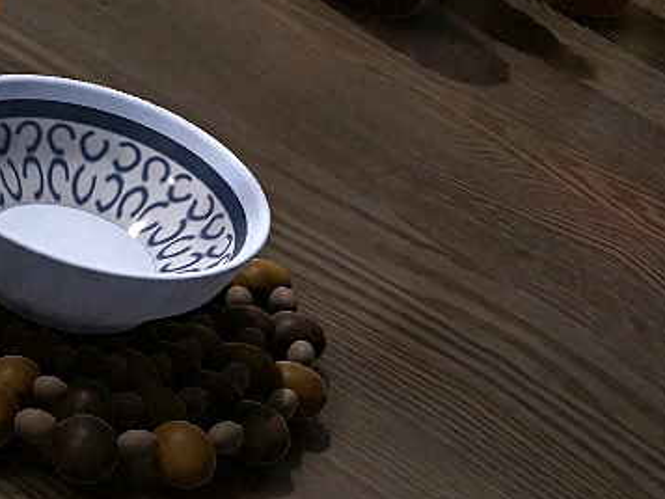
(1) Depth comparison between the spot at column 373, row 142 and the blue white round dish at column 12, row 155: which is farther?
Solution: the spot at column 373, row 142
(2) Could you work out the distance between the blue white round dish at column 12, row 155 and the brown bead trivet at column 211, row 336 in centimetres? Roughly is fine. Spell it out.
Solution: eight centimetres
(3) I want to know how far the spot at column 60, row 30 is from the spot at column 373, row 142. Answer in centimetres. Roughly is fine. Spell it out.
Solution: twelve centimetres
